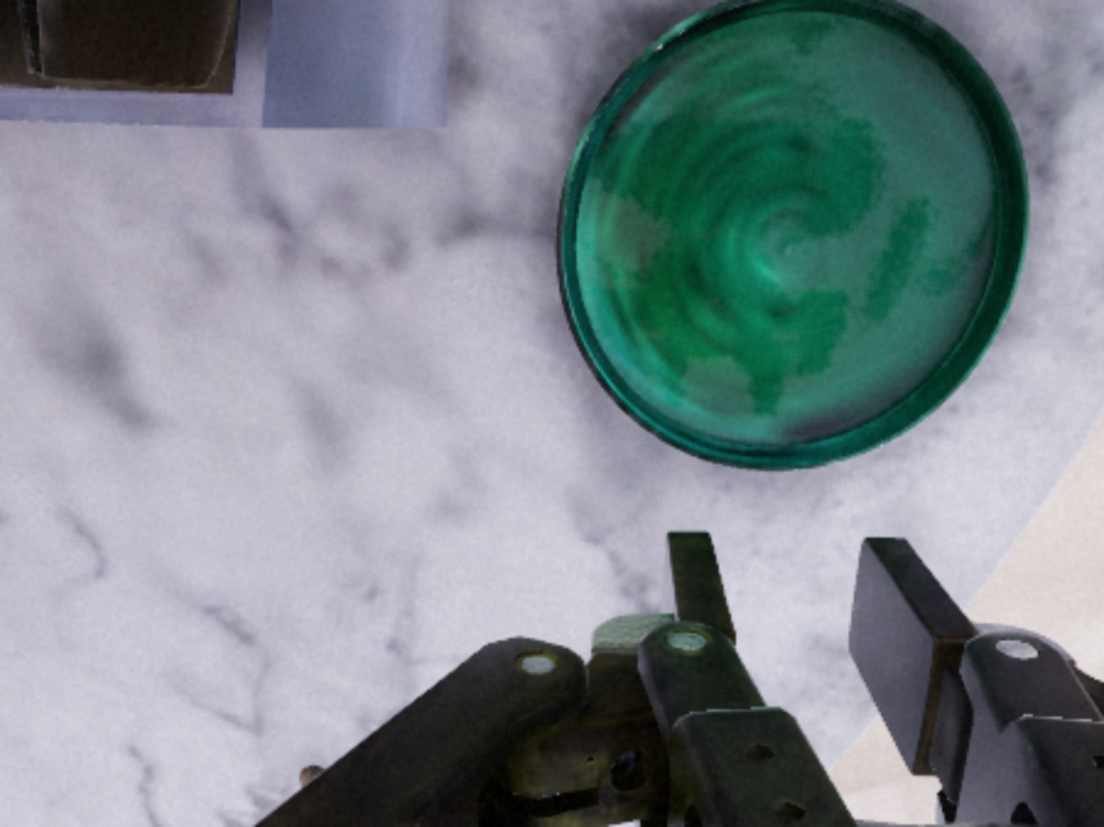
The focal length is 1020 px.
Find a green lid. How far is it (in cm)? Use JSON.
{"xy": [771, 231], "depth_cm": 19.9}
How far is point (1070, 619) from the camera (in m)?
1.058
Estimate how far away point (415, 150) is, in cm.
20.0
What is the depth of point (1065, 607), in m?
1.053
